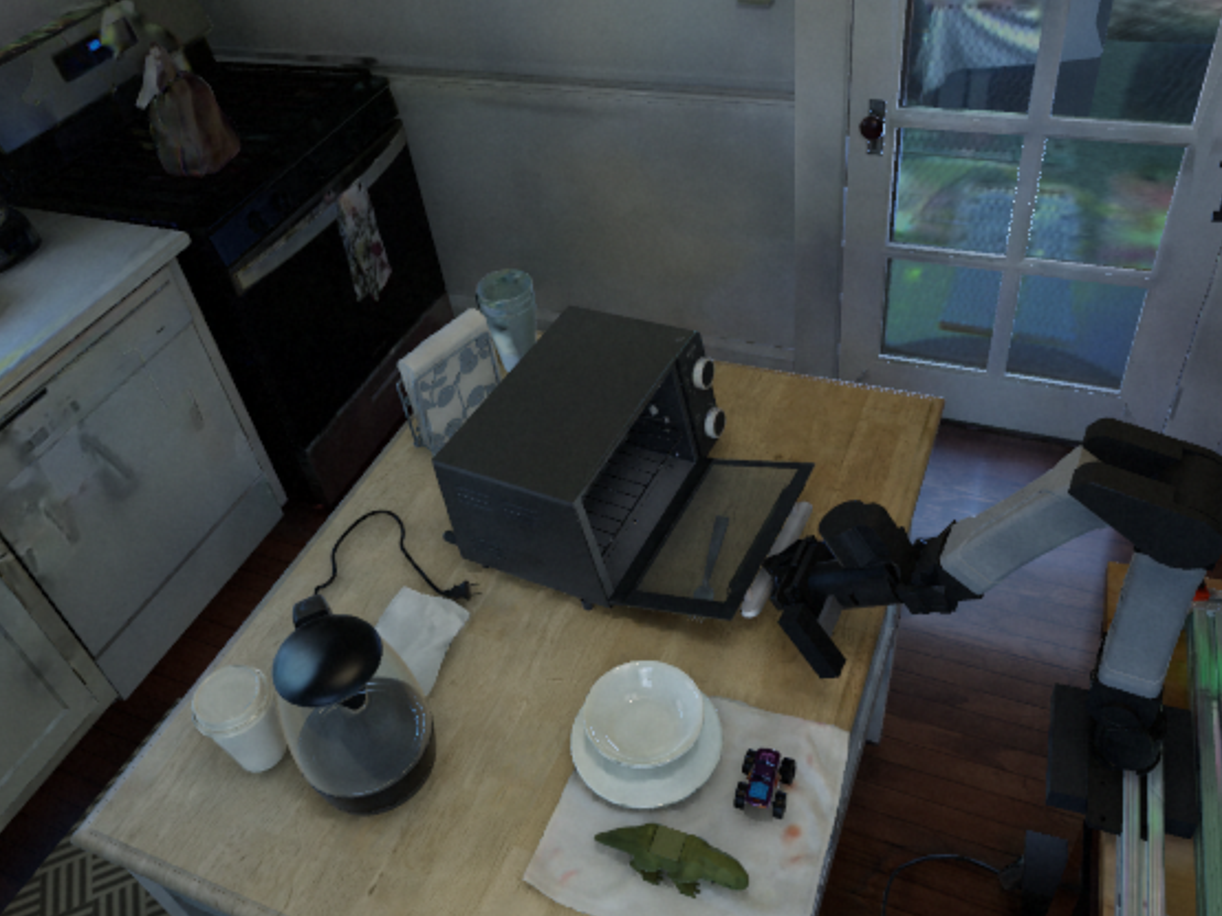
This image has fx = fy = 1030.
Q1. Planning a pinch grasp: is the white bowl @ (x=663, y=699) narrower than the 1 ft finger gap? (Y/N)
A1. Y.

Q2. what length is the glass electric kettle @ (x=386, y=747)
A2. 0.8 ft.

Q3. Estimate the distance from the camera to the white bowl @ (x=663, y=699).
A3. 4.0 ft.

